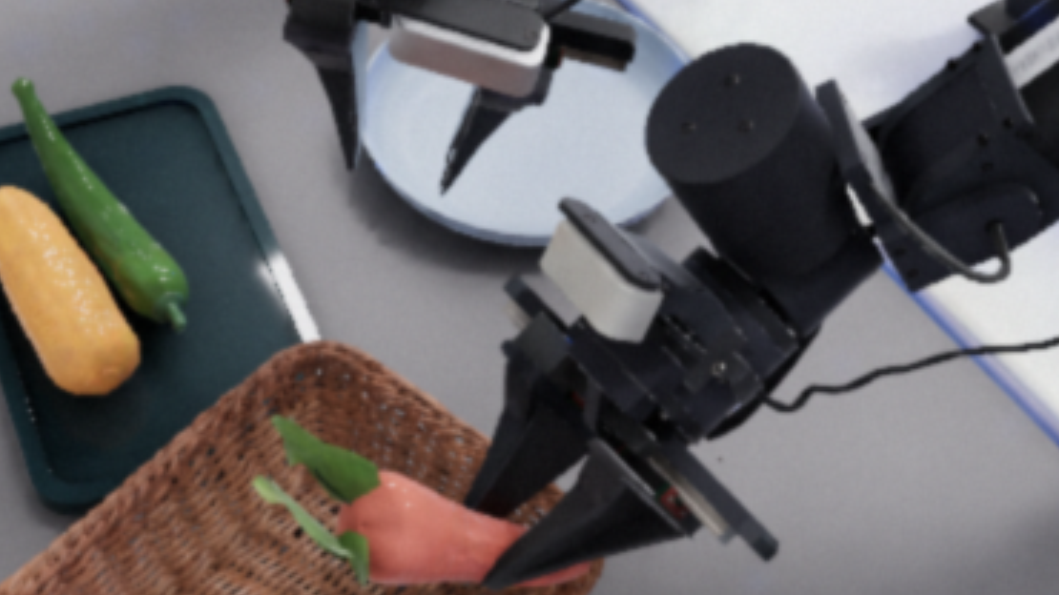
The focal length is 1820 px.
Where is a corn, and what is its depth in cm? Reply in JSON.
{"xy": [84, 321], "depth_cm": 89.9}
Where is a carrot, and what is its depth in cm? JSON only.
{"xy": [407, 533], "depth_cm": 67.6}
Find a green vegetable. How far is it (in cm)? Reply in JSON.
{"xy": [81, 201], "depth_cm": 97.1}
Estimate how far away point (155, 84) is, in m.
1.065
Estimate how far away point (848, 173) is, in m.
0.662
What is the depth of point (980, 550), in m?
0.904
